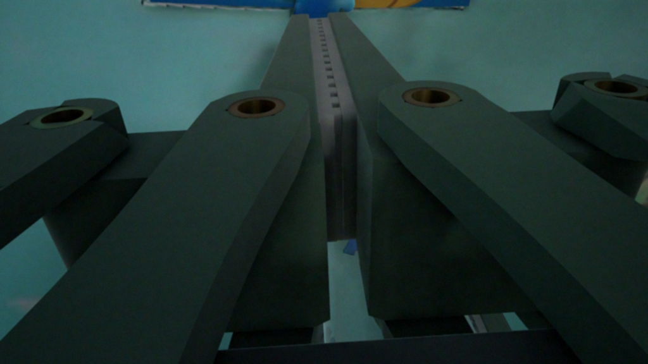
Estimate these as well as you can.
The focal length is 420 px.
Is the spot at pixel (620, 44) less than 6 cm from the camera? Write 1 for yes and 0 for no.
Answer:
0
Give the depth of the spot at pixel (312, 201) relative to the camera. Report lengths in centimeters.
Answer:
~4.4 cm
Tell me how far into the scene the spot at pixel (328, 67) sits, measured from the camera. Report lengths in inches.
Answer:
~2.9 in
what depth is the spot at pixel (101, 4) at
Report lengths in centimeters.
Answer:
~13.1 cm
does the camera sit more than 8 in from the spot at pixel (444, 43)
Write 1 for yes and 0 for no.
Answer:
0
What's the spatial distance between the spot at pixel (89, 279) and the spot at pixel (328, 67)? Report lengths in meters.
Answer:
~0.058 m
